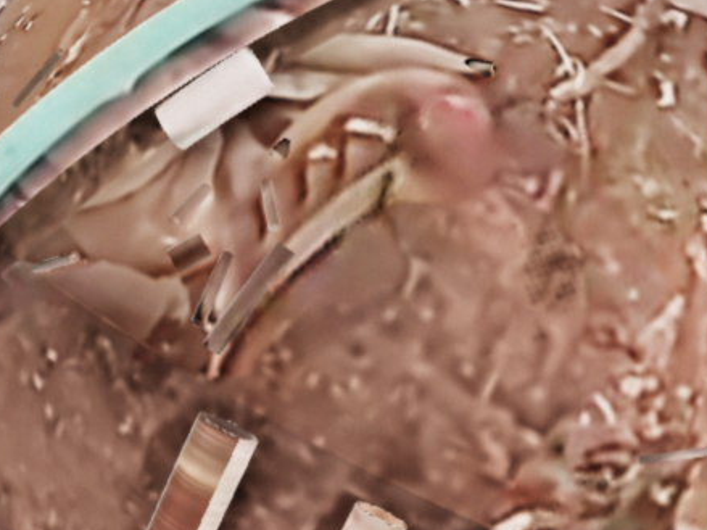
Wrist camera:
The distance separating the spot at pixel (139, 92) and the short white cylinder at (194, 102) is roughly 1 inch.
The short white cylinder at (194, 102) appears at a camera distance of 7 inches.
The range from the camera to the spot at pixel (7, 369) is 8 inches.
